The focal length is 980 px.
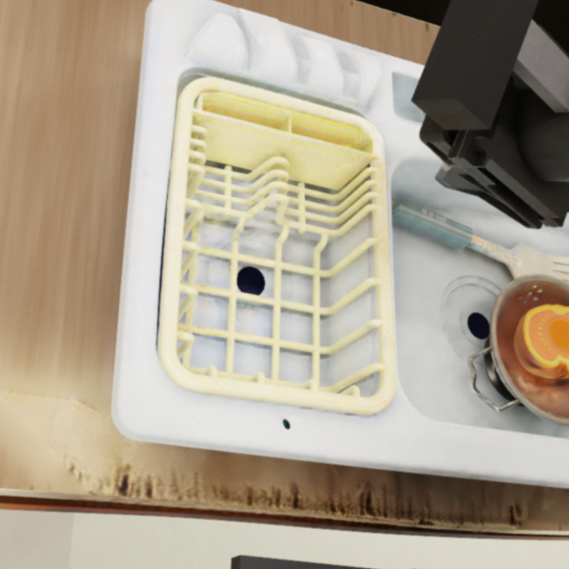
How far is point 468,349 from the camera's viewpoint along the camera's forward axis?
65.7cm

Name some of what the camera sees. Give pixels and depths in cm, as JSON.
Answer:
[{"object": "orange toy food slice", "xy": [545, 349], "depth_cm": 62.5}, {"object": "yellow dish rack", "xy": [337, 148], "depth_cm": 58.0}, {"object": "spatula", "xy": [523, 258], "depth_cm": 69.2}]

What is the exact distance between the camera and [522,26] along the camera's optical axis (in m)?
0.415

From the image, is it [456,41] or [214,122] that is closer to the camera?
[456,41]

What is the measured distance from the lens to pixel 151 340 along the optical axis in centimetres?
49.4

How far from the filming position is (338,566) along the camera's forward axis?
0.590m

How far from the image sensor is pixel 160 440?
484 mm

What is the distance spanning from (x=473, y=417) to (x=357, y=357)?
11.4 cm

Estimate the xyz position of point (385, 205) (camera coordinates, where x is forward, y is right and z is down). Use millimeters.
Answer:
(578, 59, -47)

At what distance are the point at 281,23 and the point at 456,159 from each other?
0.195 meters

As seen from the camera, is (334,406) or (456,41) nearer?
(456,41)

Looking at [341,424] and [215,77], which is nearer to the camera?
[341,424]

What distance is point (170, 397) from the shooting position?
48.7 centimetres

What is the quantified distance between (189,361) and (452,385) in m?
0.183

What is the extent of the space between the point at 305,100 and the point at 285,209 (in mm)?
72

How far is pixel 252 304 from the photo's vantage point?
0.589 m

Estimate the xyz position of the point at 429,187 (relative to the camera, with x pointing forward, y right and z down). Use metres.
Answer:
(0.653, 0.097, -0.065)

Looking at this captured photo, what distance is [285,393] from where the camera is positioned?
50.7 cm
